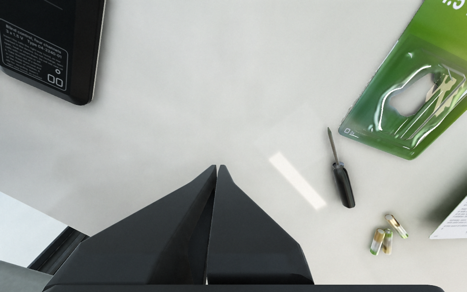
Which side would I find the black screwdriver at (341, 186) on relative to my fingers, left or right? Reply in plain English. Right for the black screwdriver.
How much should the claw move across and up or down to aim at the green battery blister pack at (444, 18), in cm? Reply in plain English. Correction is 13.6 centimetres to the right and 8.6 centimetres up.
Fingertips to the battery at (395, 225), what's the distance, in cm? Reply in plain English. approx 20.4 centimetres
How far ahead of the fingertips, in the direction they point, is the black screwdriver, in cm? Reply in plain English. 3.0 centimetres forward.
Does the TCP fall short of the green battery blister pack at (444, 18) after 2 centimetres along its heading? Yes.
